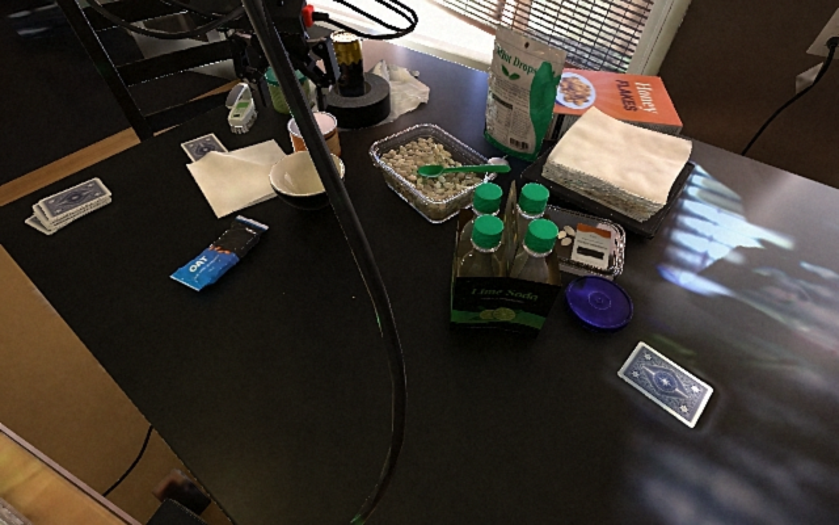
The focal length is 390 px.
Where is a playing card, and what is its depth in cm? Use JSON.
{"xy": [645, 368], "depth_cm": 47.0}
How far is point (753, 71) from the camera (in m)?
1.088
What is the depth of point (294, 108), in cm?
9.8
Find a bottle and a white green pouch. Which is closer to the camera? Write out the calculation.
Bottle: pixel (481, 263), depth ≈ 41.7 cm
White green pouch: pixel (525, 114), depth ≈ 66.4 cm
Depths: 41.7 < 66.4
Closer: bottle
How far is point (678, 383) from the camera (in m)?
0.457
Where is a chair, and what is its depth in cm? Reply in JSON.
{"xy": [182, 62], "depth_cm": 109.3}
